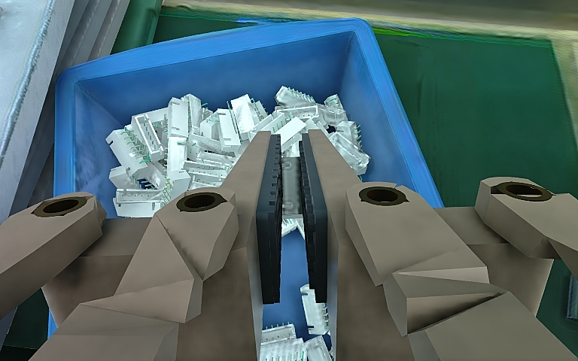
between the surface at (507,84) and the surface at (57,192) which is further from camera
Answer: The surface at (507,84)
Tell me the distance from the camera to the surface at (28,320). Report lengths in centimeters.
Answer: 15 centimetres
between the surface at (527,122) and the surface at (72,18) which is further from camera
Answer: The surface at (527,122)
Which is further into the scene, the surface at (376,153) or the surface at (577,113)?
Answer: The surface at (577,113)
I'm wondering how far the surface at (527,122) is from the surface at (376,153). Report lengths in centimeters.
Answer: 11 centimetres
